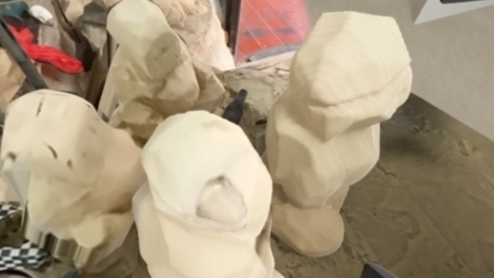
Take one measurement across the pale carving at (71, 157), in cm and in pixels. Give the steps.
Actual span ~ 12.4 cm
Opposite edges: (42, 246), (90, 104)
Apparent span = sqrt((90 - 42)**2 + (246 - 104)**2) = 150 px
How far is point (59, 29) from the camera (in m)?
0.752
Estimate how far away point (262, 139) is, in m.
0.353
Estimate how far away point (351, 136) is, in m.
0.218
